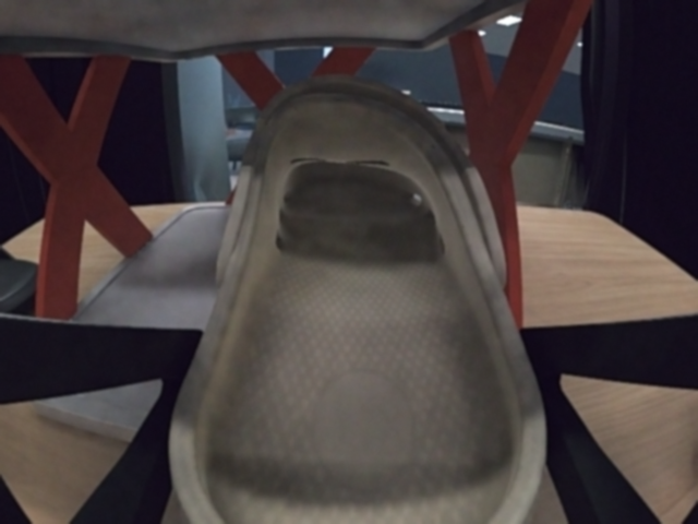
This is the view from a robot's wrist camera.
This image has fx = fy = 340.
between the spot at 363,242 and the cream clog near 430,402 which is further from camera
The spot at 363,242
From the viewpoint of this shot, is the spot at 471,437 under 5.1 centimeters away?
No
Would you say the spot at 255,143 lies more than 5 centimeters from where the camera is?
Yes
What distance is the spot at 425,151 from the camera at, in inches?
About 4.4 inches
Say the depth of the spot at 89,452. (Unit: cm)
About 9.4 centimeters
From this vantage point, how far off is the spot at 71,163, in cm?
About 14.4 centimeters
